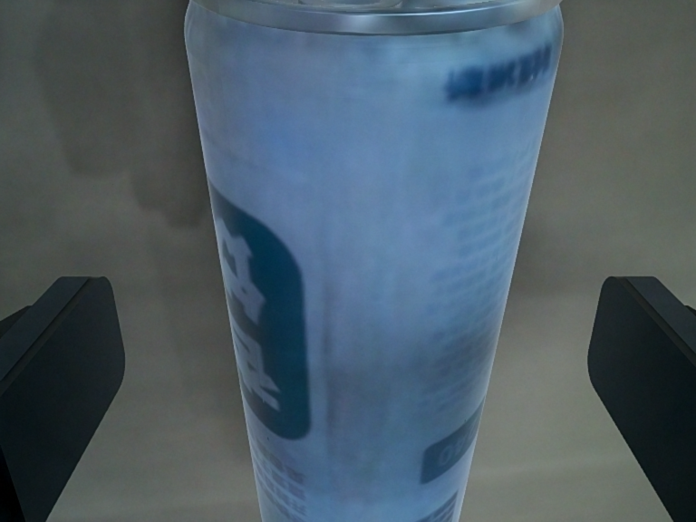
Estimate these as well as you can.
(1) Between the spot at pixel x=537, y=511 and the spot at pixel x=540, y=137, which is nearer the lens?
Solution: spot at pixel x=540, y=137
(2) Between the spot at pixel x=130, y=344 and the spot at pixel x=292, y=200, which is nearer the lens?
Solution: spot at pixel x=292, y=200
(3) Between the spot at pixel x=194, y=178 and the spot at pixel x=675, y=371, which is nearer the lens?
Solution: spot at pixel x=675, y=371
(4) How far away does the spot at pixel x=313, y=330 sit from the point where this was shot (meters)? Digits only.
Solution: 0.087
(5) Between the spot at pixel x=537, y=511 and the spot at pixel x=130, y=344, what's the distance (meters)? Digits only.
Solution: 0.152
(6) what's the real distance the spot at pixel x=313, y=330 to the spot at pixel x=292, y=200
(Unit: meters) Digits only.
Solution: 0.022
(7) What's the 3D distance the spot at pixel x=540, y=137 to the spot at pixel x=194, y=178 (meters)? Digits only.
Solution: 0.077
